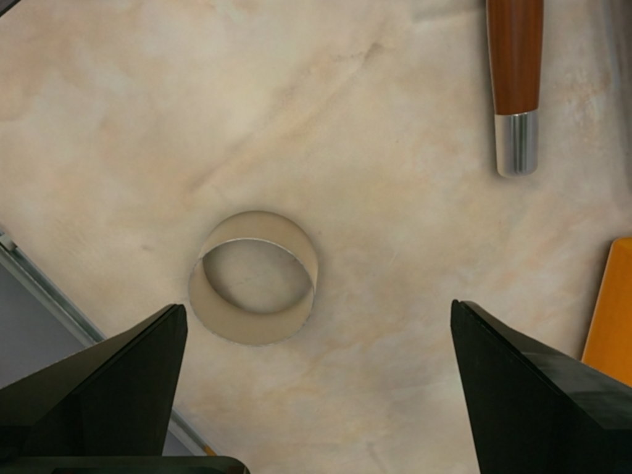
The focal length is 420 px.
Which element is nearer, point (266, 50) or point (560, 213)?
point (266, 50)

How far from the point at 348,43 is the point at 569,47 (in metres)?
0.108

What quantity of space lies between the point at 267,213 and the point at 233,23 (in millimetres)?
96

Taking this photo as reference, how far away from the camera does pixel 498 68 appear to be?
19.5 cm

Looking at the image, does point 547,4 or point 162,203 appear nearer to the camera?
point 547,4

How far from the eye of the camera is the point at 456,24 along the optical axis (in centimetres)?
20.1

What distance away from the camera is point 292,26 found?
0.663 feet

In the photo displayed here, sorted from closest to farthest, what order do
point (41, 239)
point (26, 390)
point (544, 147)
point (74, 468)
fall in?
point (74, 468) < point (26, 390) < point (544, 147) < point (41, 239)

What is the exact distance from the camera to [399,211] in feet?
0.788

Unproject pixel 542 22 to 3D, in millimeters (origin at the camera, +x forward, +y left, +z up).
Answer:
(186, -100, 95)

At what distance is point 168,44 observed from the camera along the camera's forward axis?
20.5cm

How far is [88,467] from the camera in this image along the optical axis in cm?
6.9

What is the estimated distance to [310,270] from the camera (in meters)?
0.222

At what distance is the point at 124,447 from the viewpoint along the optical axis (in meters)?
0.107

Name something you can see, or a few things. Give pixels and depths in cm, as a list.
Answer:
- scraper (512, 70): 19.2 cm
- metal ring cutter (217, 321): 24.2 cm

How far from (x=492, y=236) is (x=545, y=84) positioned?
84 millimetres

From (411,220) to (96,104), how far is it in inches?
7.07

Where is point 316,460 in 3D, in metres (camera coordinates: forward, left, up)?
(0.323, -0.001, -0.171)
